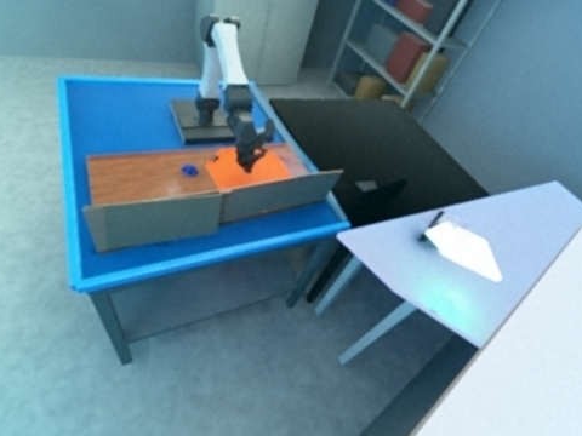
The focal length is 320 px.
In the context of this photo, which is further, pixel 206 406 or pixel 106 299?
pixel 206 406

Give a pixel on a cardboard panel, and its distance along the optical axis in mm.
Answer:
(165, 223), 864 mm

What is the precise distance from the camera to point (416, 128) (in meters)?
1.857

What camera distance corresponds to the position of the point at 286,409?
138.5 cm

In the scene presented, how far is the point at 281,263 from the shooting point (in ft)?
5.255

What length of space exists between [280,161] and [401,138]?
2.713 feet

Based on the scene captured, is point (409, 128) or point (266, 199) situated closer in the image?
point (266, 199)

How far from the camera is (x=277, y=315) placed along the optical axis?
5.420 ft

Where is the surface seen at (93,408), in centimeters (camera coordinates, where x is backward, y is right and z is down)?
(-122.7, -75.3, 73.3)

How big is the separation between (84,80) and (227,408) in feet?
4.875

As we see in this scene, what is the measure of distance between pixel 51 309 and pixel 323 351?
1.259 metres

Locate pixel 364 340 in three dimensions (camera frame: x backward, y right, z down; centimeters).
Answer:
(-136.7, 32.3, 53.6)

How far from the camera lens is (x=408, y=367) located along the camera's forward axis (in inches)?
64.95

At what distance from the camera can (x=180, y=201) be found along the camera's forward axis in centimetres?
81.8

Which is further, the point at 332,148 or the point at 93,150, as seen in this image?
the point at 332,148

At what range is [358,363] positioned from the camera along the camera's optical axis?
159.6cm

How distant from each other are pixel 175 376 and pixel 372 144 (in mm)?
1424

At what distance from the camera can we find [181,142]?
4.091 ft
